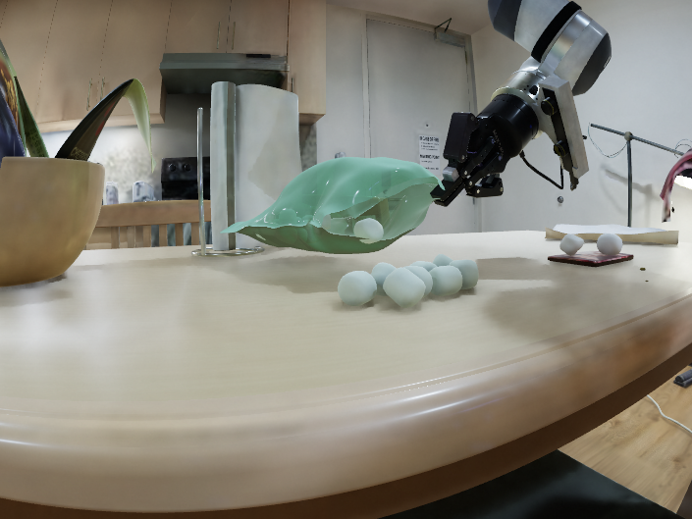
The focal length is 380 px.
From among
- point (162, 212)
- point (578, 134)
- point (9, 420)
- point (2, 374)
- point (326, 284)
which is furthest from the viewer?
point (162, 212)

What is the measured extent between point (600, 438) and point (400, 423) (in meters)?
1.458

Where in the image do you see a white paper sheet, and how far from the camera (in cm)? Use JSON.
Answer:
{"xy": [628, 235], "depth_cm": 56.5}

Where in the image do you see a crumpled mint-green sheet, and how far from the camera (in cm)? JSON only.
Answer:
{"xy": [364, 182], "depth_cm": 34.9}

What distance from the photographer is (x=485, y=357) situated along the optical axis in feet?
0.508

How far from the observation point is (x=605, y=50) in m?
0.342

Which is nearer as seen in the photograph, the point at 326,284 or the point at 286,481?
the point at 286,481

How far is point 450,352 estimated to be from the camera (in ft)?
0.539

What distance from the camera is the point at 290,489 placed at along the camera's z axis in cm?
10.8

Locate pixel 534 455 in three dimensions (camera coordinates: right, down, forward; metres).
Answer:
(0.122, 0.131, 0.206)

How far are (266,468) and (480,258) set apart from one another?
1.386 ft

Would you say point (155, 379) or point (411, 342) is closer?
point (155, 379)

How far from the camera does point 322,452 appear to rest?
110 millimetres

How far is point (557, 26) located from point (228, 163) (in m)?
0.514

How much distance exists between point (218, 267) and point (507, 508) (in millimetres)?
487

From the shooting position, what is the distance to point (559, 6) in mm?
344

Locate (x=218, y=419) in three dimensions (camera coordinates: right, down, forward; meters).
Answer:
(-0.042, 0.053, 0.113)

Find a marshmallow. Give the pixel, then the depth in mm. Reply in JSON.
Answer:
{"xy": [406, 287], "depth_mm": 239}

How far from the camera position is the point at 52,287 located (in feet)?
0.995

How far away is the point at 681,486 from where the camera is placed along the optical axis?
2.272ft

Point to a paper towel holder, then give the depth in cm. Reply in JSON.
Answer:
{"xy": [202, 251], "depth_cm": 55.2}
